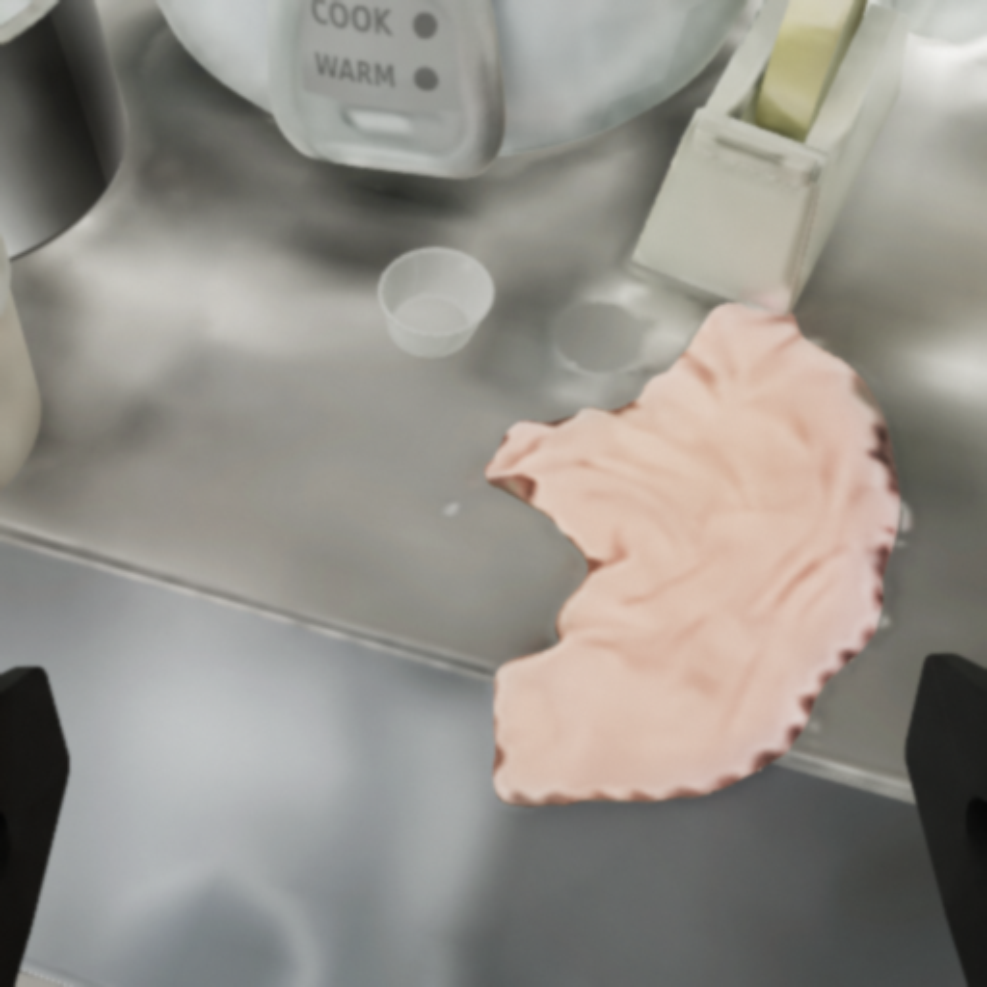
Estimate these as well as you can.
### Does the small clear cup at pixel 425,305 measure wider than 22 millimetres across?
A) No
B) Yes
B

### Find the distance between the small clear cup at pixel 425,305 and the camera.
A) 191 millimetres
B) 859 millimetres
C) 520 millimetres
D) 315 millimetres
C

